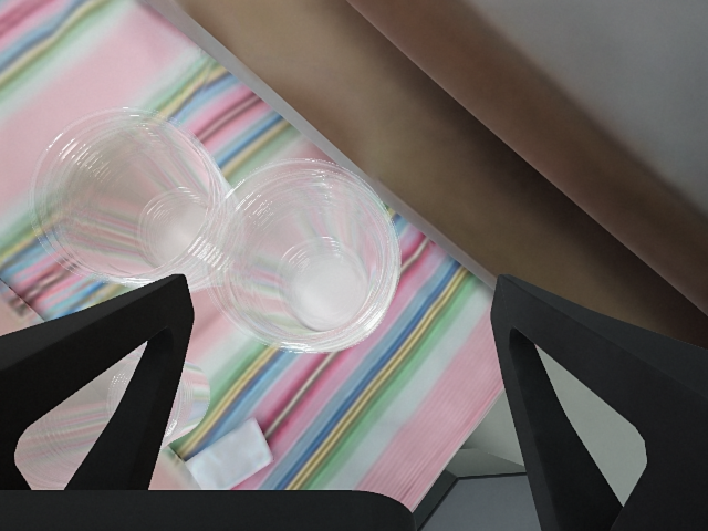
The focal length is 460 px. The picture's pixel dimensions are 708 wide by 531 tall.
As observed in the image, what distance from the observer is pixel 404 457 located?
0.281 meters

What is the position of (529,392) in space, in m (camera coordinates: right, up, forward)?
(0.039, -0.028, 0.101)

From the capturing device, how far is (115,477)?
9.1 cm

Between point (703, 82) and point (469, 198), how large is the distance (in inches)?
5.72

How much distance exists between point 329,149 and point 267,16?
81mm

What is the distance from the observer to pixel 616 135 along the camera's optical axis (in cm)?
10.2

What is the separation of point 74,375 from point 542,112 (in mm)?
110

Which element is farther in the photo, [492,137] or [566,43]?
[492,137]

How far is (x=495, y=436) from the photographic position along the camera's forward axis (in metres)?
0.726

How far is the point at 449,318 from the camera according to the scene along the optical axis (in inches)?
12.11

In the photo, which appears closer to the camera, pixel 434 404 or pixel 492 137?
pixel 492 137

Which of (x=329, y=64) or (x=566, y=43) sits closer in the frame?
(x=566, y=43)

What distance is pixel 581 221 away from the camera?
8.58 inches

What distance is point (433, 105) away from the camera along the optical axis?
0.226 m

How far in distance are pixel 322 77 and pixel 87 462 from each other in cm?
21.7

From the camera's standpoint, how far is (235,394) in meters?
0.289

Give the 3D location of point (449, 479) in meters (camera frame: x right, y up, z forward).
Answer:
(0.100, -0.225, 0.483)
